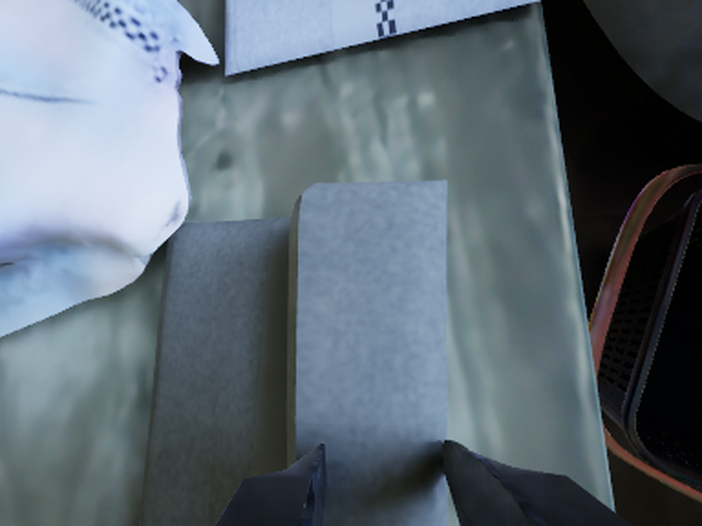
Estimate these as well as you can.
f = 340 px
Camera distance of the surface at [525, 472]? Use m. About 0.057 m from the camera.
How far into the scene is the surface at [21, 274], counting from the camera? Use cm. The depth is 16.6 cm.
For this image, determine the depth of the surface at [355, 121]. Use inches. The camera is 6.0 in from the surface at [355, 121].
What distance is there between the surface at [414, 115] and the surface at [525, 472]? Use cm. Around 13.4 cm.
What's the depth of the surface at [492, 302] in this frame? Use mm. It's roughly 129 mm from the lens.
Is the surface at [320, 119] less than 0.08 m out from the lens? No
